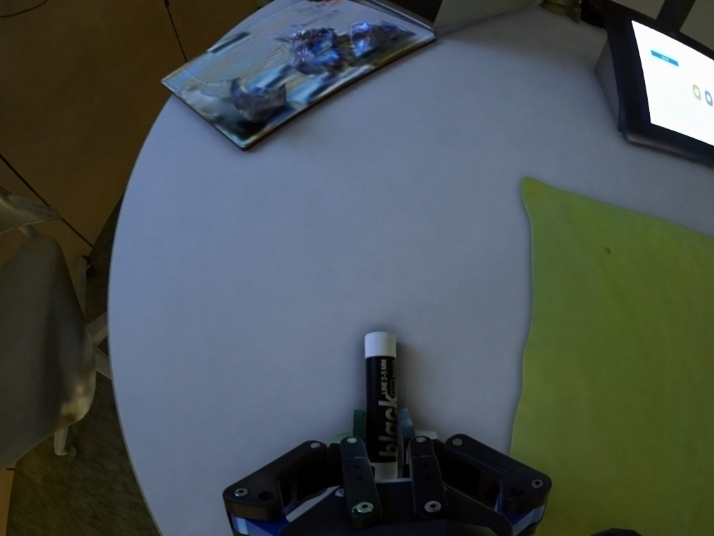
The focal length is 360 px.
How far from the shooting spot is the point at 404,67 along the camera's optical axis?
36.6 cm

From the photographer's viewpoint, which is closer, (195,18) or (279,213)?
(279,213)

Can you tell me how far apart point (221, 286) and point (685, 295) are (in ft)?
1.334

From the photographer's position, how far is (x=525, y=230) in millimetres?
271

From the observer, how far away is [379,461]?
0.601ft

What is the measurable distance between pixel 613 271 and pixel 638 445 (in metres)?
0.143

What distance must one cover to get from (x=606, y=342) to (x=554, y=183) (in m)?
0.151

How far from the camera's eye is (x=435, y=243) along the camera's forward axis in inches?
10.46

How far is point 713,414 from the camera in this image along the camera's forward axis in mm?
189

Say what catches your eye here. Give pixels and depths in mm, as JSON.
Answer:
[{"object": "booklet", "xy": [256, 98], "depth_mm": 291}, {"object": "black tablet", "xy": [675, 85], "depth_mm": 306}]

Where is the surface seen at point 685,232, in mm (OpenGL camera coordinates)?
(347, 38, -270)

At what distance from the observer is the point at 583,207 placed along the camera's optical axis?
10.94 inches

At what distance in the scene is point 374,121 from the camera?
0.324m

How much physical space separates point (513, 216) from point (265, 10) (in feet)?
1.566

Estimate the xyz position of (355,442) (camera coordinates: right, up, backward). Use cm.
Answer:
(-0.1, -8.4, -16.0)

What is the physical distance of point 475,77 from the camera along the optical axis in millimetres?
362

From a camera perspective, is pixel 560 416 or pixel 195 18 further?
pixel 195 18

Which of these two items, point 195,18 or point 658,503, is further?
point 195,18
